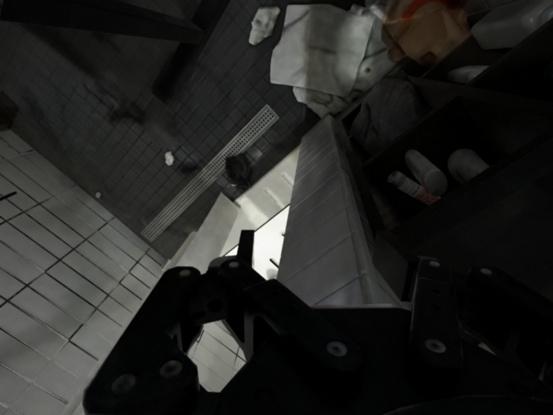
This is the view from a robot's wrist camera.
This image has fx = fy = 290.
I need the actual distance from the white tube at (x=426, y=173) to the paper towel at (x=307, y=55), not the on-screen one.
746 millimetres.
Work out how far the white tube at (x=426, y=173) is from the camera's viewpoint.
433 millimetres.
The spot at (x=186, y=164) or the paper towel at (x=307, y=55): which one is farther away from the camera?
The spot at (x=186, y=164).
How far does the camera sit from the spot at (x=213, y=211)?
1153 millimetres.
